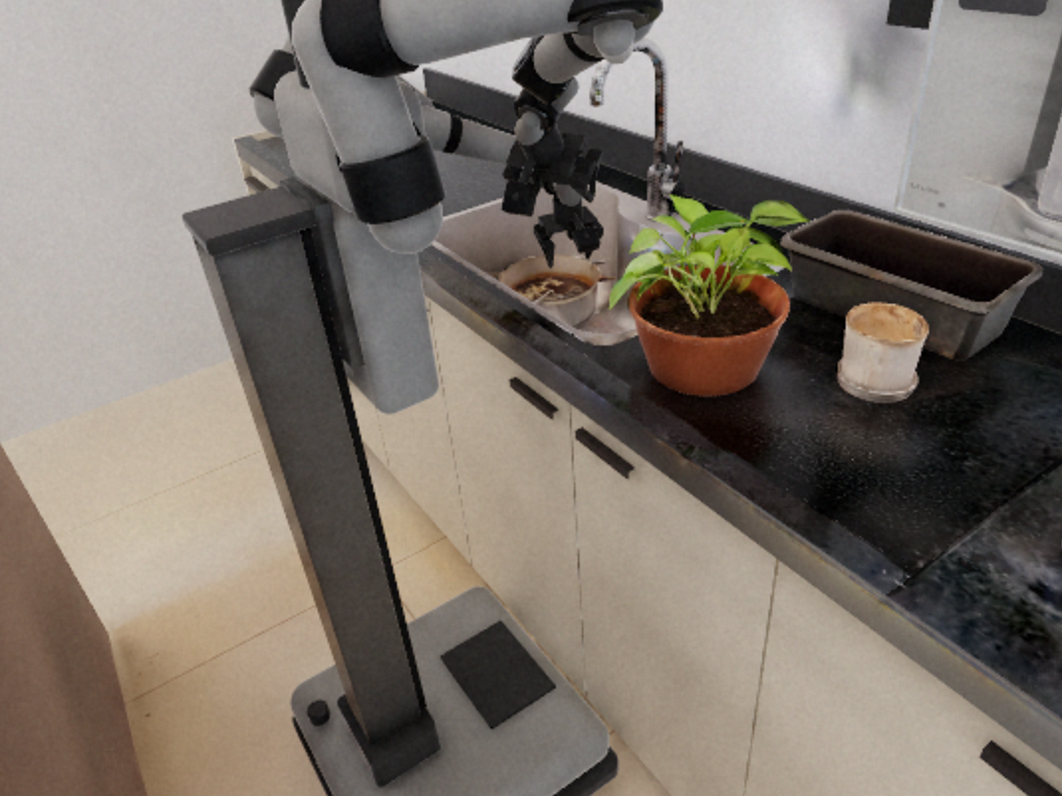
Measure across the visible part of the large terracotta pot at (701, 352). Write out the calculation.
Actual size ≈ 24.3 cm
Edge pixels: (663, 383), (738, 216)
Apparent size = √((738 - 663)² + (383 - 216)²) = 183 px
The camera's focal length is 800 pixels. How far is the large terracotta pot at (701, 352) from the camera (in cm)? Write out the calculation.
Distance from the camera = focal length · actual size / apparent size = 800 · 24.3 / 183 = 106.2 cm
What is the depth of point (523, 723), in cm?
148.1
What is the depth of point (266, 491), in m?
2.396
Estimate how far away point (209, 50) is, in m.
2.561
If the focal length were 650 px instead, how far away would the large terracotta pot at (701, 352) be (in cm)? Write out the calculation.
Distance from the camera = focal length · actual size / apparent size = 650 · 24.3 / 183 = 86.3 cm
